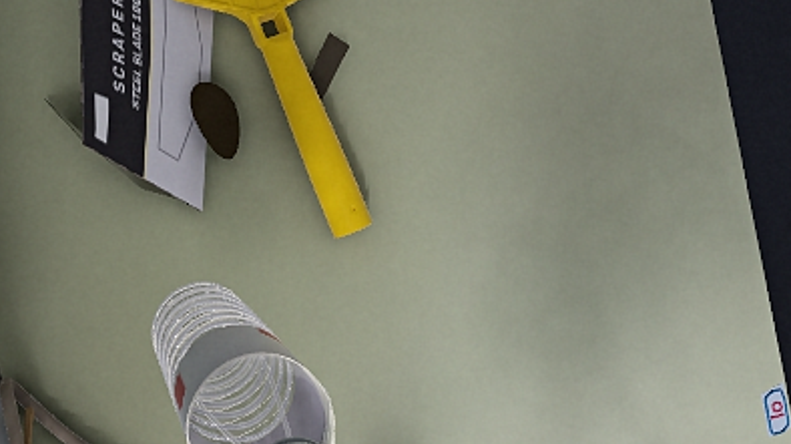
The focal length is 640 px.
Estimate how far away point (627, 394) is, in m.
0.52
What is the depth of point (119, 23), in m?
0.39
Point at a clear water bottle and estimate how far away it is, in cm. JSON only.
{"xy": [237, 438], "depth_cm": 24.8}
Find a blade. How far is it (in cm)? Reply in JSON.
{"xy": [322, 79], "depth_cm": 44.8}
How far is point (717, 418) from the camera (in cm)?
54.6
